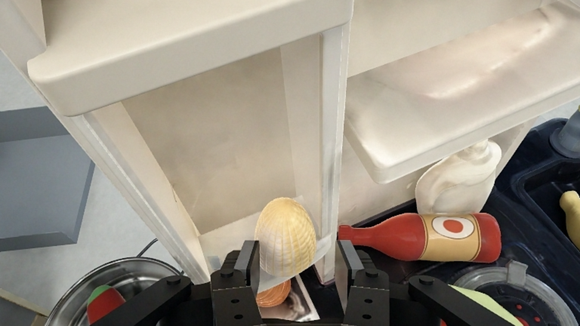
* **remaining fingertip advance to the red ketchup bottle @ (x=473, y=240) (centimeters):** 7.1
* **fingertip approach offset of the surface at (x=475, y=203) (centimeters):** 9.1
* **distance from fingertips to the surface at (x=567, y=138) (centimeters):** 27.2
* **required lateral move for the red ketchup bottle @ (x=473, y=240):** right
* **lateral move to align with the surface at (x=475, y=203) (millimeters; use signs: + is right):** +125
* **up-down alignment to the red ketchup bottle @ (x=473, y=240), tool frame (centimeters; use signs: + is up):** -1.4
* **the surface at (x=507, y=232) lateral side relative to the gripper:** right
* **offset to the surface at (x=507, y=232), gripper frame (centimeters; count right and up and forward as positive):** (+15.9, -2.1, +10.8)
